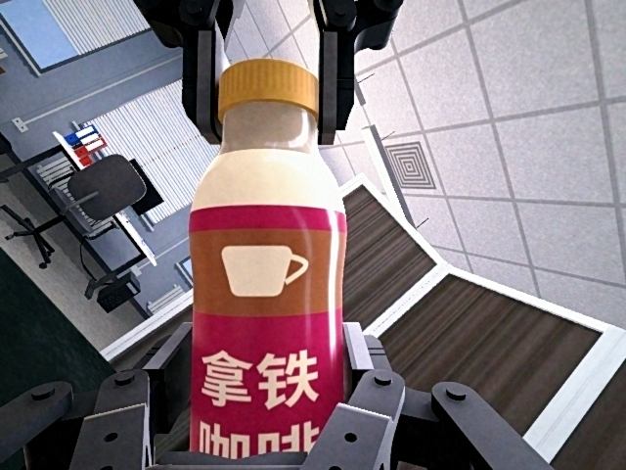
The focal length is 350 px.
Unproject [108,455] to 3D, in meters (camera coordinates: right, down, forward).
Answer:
(-0.039, 0.042, 0.066)

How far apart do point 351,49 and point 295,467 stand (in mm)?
136

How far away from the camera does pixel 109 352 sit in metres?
1.062

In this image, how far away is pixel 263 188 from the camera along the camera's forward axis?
107 mm

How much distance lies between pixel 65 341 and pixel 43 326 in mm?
57

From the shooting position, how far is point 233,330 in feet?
0.345

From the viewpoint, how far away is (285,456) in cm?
7.4

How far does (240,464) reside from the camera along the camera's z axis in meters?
0.072

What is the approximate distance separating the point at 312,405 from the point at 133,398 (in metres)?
0.051

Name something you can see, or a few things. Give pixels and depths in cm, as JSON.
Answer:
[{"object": "magenta latte bottle", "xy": [241, 366], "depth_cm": 10.4}]

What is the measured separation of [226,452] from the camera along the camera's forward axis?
103 mm

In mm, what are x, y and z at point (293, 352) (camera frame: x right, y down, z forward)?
(-6, 35, 106)

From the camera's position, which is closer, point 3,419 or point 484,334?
point 3,419

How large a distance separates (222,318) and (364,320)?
1142mm

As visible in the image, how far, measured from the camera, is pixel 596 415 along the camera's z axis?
2.497ft

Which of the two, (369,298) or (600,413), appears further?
(369,298)

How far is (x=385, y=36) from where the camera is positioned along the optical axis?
0.146 metres

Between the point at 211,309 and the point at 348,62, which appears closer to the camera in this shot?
the point at 211,309
